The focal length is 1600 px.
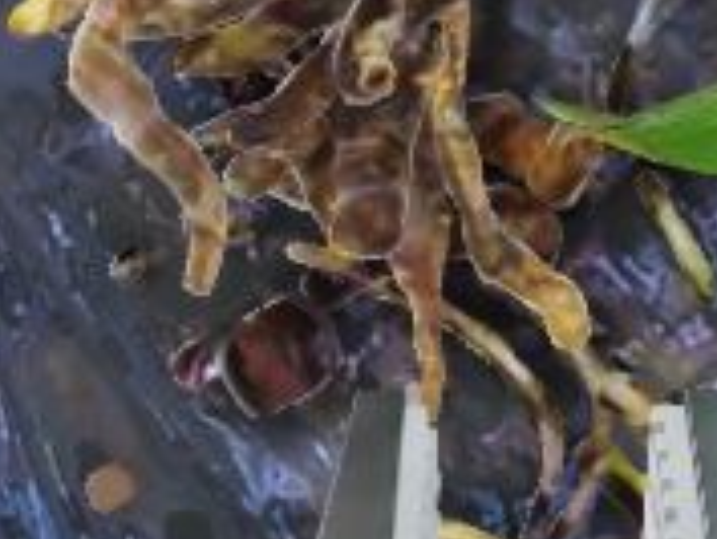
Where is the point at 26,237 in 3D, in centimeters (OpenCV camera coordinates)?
(-7.2, -0.7, 35.6)

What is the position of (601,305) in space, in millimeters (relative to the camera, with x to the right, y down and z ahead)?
(49, 7, 319)

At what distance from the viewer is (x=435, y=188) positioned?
0.302 meters

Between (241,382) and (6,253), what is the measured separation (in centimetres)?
6.3

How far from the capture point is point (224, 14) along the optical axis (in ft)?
0.931

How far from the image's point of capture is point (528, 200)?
308mm

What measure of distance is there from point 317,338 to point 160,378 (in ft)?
0.142

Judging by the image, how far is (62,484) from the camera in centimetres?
36.1

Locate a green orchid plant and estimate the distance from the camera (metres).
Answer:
(382, 172), 0.284 metres

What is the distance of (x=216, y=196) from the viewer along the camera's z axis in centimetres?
25.2

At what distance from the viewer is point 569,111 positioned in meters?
0.293

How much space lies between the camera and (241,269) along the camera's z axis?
0.343m

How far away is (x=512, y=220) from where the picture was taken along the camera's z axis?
0.305m

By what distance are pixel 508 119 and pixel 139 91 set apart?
0.256 ft
